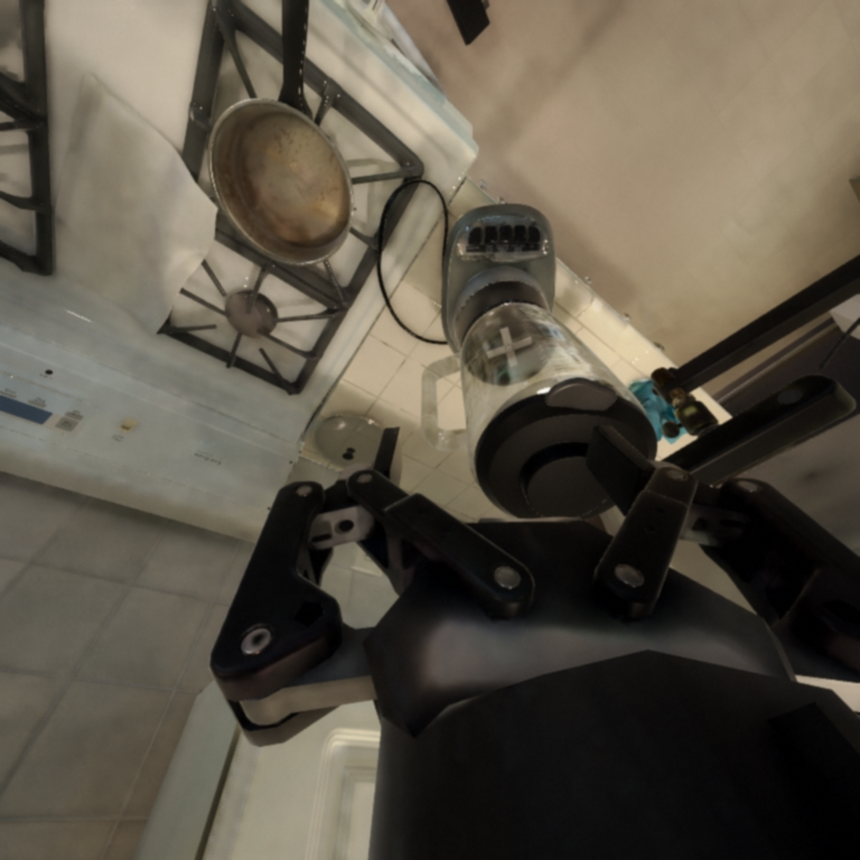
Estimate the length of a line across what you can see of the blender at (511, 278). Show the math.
True size: about 14.8 cm
Opposite edges: (442, 278), (556, 278)
Size in the image = 556 - 442 = 114 px
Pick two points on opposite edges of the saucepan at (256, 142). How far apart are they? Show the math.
True size: about 12.8 cm
Opposite edges: (207, 154), (318, 127)
Size in the image = sqrt((318 - 207)^2 + (154 - 127)^2) = 114 px
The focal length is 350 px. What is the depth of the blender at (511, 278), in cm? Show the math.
Depth = focal length * true size / size in the image = 350 * 14.8 / 114 = 45.4 cm
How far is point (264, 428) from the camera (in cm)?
68.9
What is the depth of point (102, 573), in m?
0.48
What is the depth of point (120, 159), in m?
0.45
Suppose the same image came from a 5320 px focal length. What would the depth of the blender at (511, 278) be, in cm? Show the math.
Depth = focal length * true size / size in the image = 5320 * 14.8 / 114 = 690.7 cm
